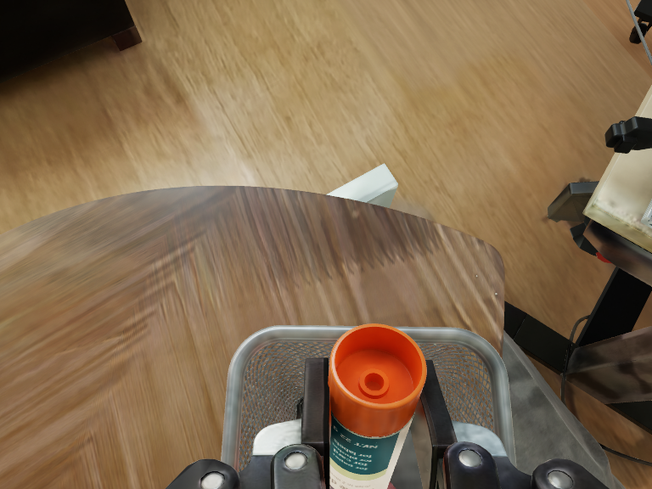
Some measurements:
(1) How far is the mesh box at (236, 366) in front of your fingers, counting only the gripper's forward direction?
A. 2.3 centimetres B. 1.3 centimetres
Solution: A
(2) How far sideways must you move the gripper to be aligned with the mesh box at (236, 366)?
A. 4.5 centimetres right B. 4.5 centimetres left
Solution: B
